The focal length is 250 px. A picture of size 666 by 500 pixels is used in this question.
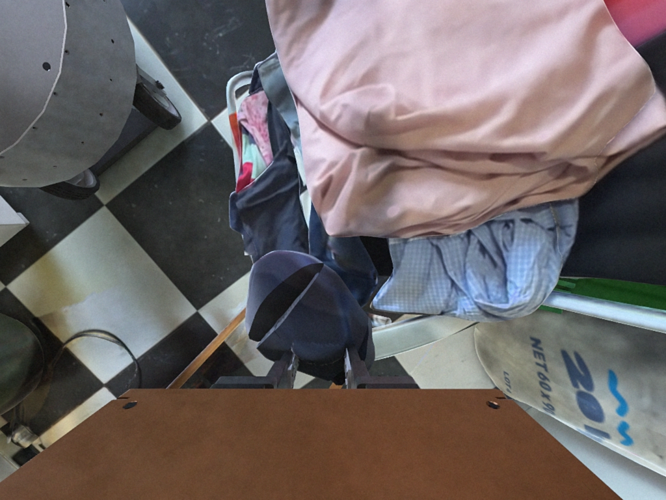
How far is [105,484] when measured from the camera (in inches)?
2.45

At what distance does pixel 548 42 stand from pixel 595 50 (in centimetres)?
3.8

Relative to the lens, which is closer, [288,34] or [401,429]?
[401,429]

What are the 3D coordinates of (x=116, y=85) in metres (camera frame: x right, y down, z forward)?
(-0.425, -0.322, 0.482)

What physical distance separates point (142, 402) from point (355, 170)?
21.6 centimetres

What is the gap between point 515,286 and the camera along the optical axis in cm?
27.7

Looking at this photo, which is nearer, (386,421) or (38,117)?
(386,421)

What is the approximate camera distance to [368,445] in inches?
2.91

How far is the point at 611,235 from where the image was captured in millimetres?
242

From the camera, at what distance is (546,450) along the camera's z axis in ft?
0.237

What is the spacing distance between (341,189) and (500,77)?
154mm

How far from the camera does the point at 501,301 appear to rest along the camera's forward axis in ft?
0.923

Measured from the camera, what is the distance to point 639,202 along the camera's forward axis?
0.731ft

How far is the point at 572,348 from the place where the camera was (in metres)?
0.574

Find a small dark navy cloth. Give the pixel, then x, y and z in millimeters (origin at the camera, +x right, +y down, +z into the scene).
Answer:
[322, 303], at (-7, 39, 178)

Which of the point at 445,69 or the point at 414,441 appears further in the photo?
the point at 445,69

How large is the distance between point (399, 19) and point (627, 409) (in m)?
0.749

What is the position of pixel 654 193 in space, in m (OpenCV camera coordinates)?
(0.279, -0.049, 0.213)
